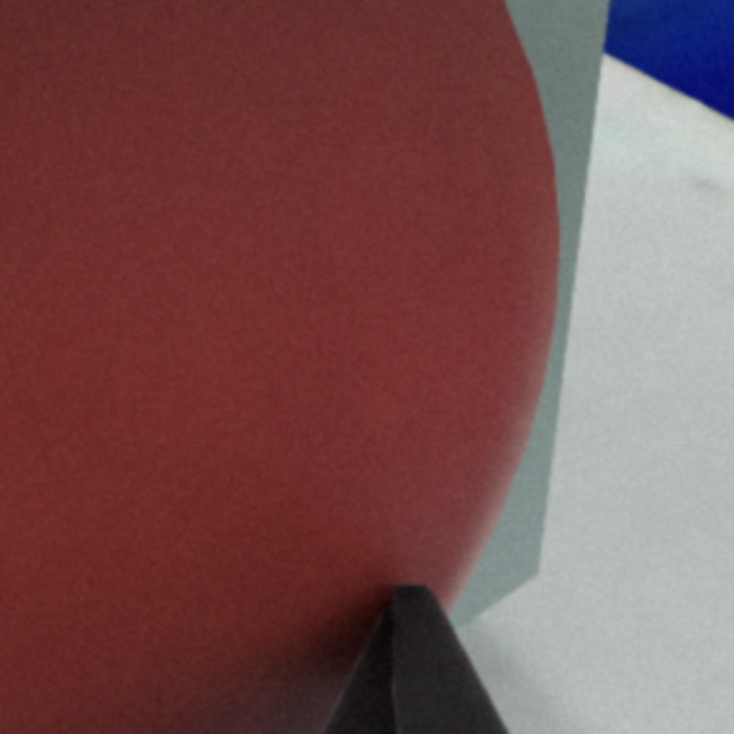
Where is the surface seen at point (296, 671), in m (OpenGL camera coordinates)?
(-0.006, -0.026, -0.108)

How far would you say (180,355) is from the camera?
3.06 inches

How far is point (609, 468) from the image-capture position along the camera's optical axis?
1.102 ft

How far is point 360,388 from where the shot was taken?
0.299 ft

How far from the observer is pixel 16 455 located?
0.07 meters

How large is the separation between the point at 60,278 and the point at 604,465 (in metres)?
0.28

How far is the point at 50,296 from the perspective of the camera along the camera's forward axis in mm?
69

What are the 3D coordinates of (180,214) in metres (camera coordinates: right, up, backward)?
(-0.011, 0.009, -0.071)

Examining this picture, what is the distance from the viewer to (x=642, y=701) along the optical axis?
284mm

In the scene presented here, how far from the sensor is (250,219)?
0.07 metres

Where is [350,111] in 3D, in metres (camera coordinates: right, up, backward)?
(-0.001, 0.016, -0.074)

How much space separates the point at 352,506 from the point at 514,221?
2.6 centimetres

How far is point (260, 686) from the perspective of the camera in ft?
0.35

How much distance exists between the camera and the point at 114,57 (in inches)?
2.46
